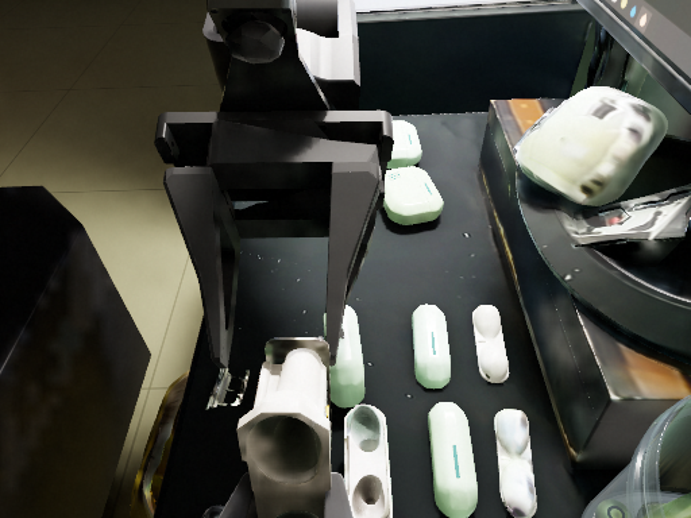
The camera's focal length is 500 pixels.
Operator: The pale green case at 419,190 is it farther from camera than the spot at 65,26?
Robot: No.
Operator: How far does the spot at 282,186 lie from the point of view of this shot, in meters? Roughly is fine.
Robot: 0.22 m.
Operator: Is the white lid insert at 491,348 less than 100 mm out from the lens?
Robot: No.
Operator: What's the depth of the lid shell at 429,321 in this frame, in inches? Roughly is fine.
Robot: Somewhere near 12 in.
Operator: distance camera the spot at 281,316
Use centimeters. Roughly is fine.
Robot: Around 33 cm.
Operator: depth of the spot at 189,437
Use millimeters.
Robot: About 276 mm.
